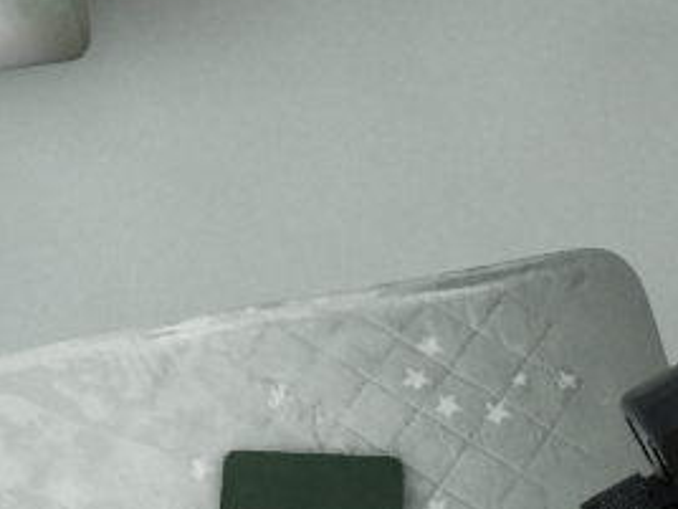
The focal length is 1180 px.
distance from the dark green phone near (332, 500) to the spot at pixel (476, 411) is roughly 16 cm
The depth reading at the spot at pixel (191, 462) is 103 cm.
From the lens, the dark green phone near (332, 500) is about 100 cm away.
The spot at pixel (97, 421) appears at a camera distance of 104 cm.
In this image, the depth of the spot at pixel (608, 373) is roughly 107 cm.
